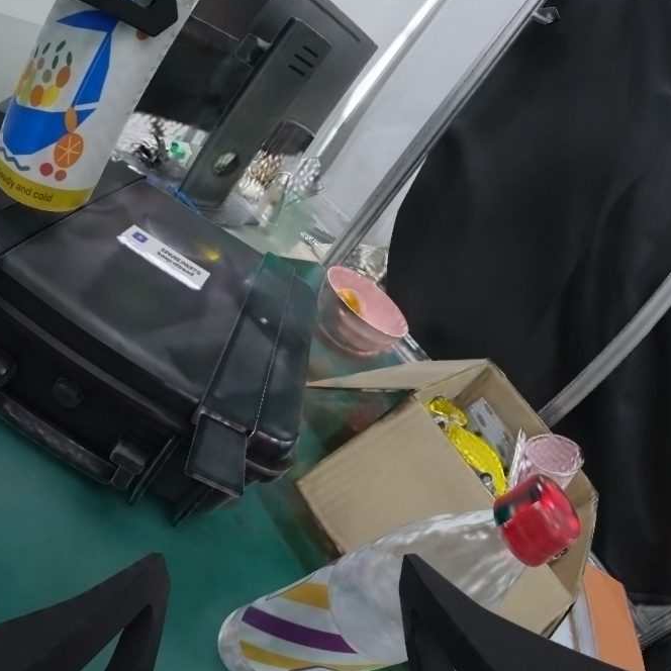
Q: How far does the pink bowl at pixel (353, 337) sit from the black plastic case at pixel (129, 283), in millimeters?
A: About 371 mm.
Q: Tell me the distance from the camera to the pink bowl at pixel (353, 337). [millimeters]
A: About 568 mm.
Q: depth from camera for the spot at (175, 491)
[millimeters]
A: About 258 mm.
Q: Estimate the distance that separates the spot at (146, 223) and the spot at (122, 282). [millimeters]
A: About 78 mm.
